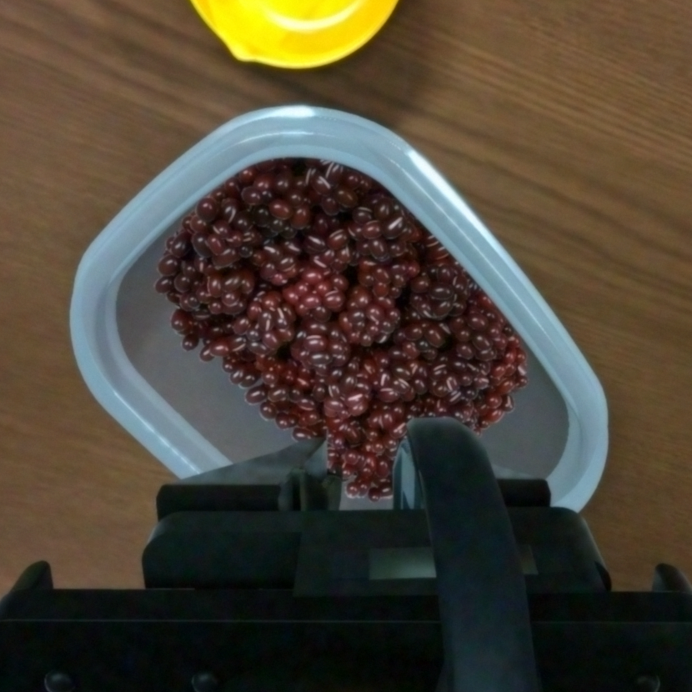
Which one's nearer, pixel 69,72 or pixel 24,415? pixel 69,72
Find the distance between pixel 24,415 and pixel 666,124. I need it in metres. 0.273
How far are pixel 621,393 and pixel 42,648 from each other, in metres? 0.256
Which is the more faraway one, pixel 330,233 or pixel 42,648? pixel 330,233
How much distance lies between pixel 69,72 and pixel 194,598, point to point, in metres? 0.205
I want to know how far pixel 666,124 is from the camera. I need it in metres. 0.252
Of the two, pixel 621,393 and pixel 194,598, which is closest to the camera? pixel 194,598
